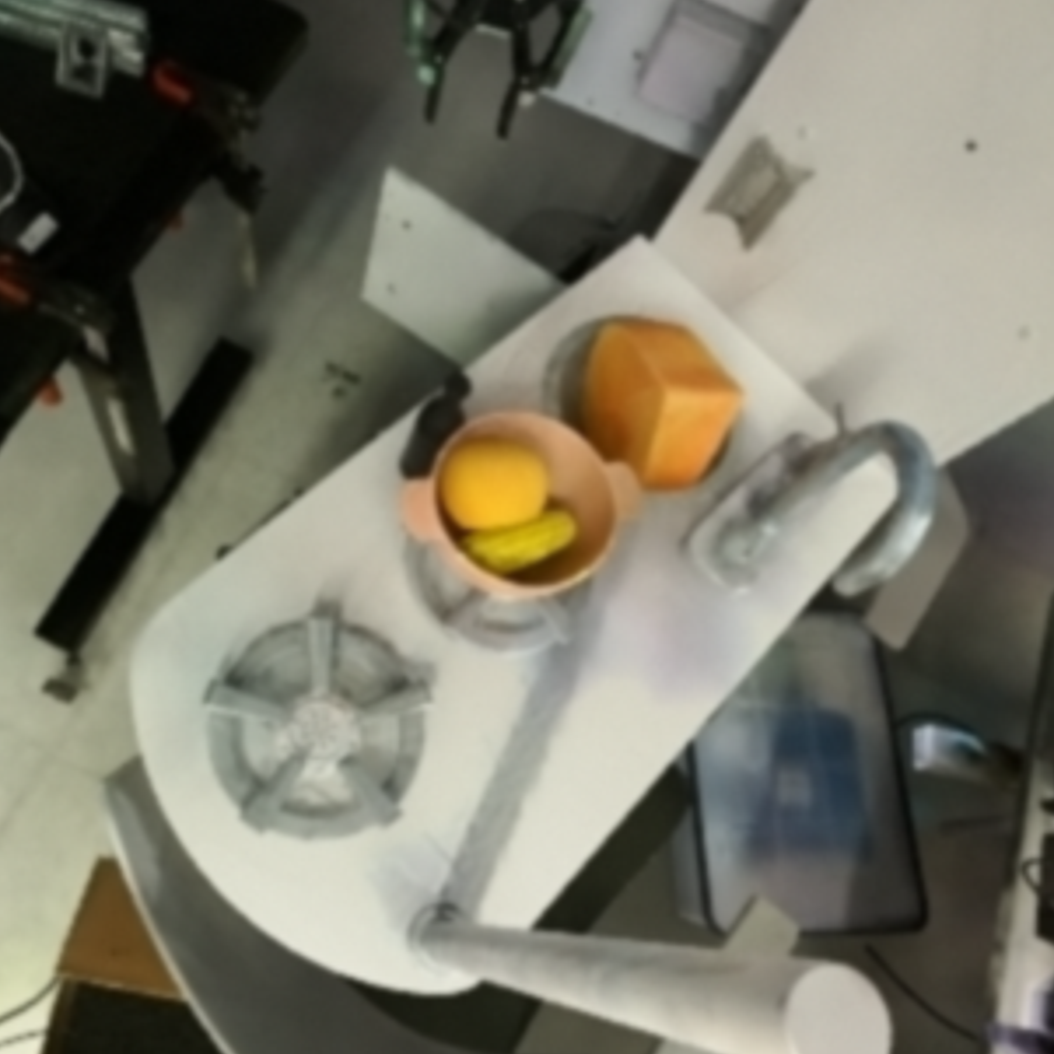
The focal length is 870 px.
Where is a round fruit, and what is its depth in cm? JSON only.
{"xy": [491, 463], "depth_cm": 51.1}
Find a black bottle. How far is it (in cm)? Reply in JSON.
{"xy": [432, 428], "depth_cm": 53.8}
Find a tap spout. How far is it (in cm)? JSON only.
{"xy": [908, 527], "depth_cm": 49.3}
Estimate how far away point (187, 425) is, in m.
1.440
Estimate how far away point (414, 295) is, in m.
0.922
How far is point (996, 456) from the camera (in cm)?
187.8
